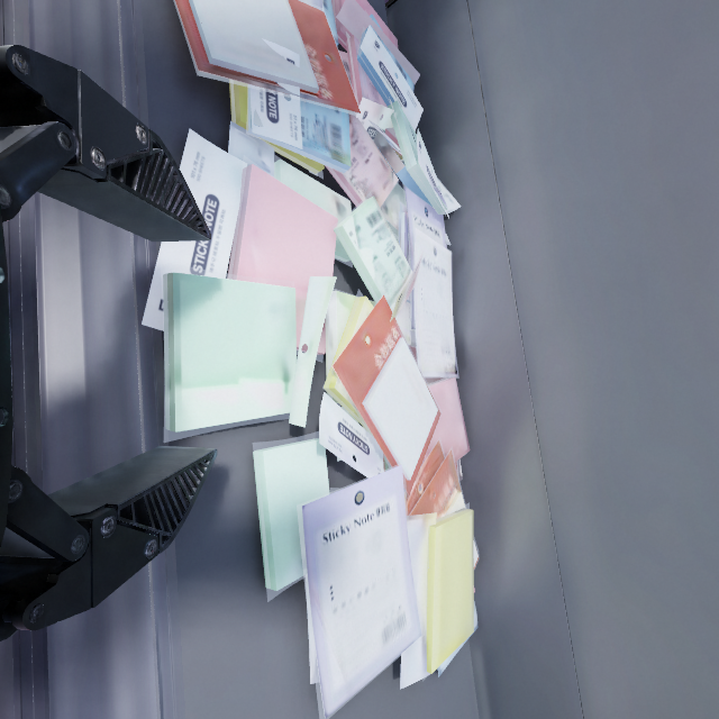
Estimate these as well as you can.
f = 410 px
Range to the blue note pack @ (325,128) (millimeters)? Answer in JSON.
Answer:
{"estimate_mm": 293}
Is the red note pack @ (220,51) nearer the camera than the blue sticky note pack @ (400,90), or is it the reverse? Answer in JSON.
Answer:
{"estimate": "red note pack"}
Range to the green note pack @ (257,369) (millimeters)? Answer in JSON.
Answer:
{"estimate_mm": 233}
